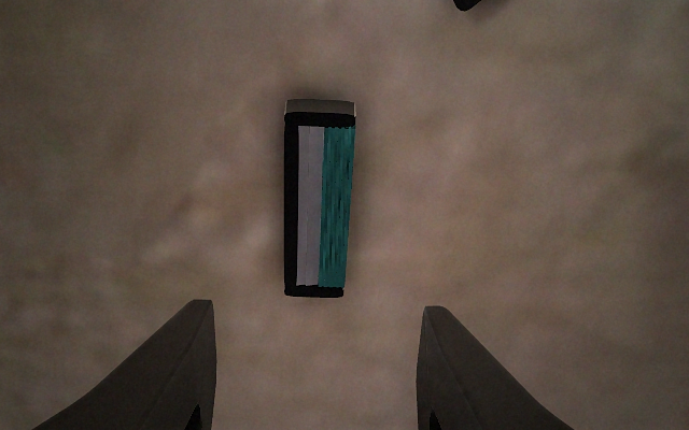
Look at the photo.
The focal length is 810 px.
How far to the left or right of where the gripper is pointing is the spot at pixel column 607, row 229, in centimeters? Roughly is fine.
5cm to the right
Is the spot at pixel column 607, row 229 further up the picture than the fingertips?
yes
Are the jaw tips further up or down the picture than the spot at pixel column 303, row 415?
up
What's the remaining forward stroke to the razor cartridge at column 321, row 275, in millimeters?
roughly 27mm
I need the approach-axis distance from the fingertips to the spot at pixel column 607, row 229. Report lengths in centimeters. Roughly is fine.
roughly 3cm
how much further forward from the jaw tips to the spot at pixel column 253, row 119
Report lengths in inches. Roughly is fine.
roughly 1in
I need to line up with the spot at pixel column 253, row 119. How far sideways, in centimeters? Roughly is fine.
1cm to the left
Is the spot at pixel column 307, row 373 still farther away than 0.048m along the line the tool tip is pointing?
no
